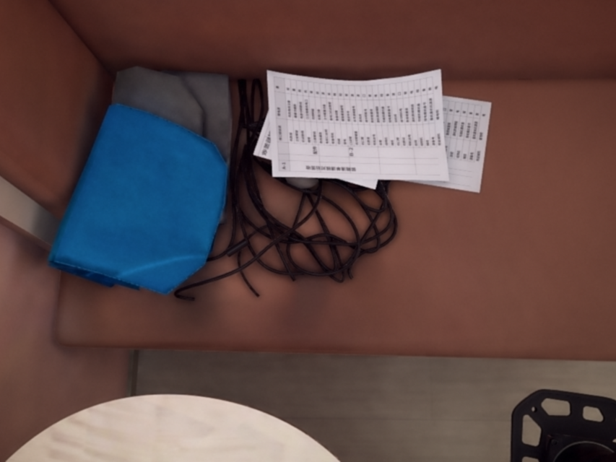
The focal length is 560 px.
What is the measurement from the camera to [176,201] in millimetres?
951

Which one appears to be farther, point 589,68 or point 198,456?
point 589,68

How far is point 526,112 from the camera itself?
3.376ft

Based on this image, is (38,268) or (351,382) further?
(351,382)

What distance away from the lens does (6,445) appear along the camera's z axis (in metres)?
0.853

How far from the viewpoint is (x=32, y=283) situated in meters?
0.927

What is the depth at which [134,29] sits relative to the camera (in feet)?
2.916

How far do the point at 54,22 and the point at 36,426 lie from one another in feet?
2.187

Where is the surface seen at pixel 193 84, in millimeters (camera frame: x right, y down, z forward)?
(-212, -270, 1026)

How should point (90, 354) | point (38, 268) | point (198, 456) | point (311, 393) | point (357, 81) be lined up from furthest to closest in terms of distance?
1. point (311, 393)
2. point (90, 354)
3. point (357, 81)
4. point (38, 268)
5. point (198, 456)

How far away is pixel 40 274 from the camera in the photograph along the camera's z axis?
95.0cm

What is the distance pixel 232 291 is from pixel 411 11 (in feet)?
1.769

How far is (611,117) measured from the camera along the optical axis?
1022mm

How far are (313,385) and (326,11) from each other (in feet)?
3.000

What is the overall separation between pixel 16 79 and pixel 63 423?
45.1 centimetres

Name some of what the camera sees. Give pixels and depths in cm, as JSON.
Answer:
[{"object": "black cables", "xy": [258, 202], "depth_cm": 97.4}, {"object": "blue cloth bag", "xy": [155, 227], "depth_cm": 92.9}, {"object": "white printed paper", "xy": [328, 119], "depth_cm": 99.0}]

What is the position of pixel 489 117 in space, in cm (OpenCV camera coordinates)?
(32.9, -20.7, 102.8)

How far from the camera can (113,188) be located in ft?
2.968
